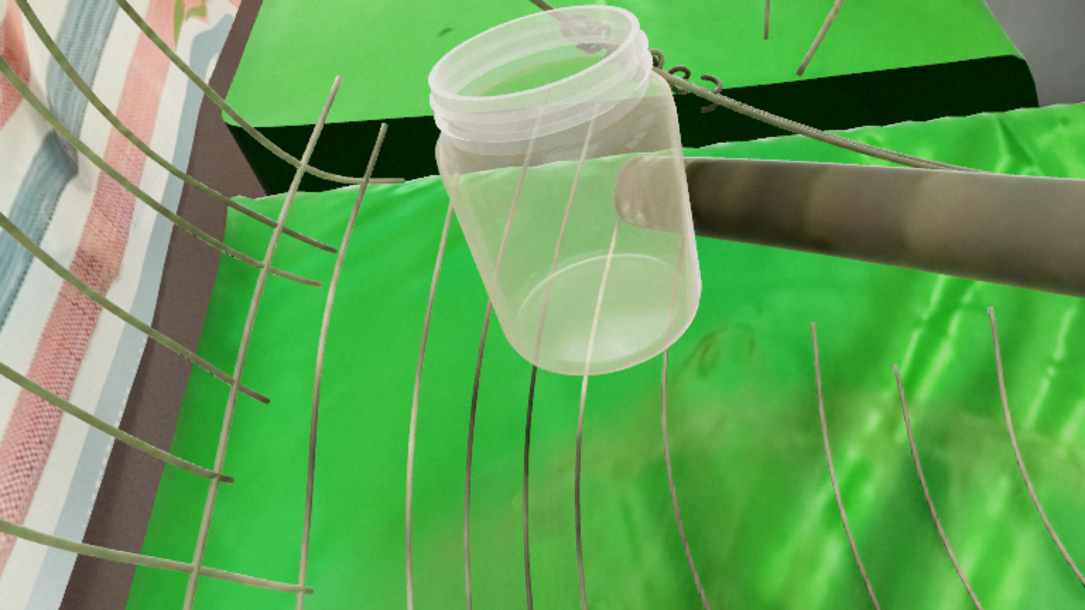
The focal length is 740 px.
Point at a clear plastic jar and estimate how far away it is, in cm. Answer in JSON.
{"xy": [550, 244], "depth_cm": 15.5}
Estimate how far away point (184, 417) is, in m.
0.263
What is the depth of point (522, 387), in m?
0.274
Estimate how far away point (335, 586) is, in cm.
23.6
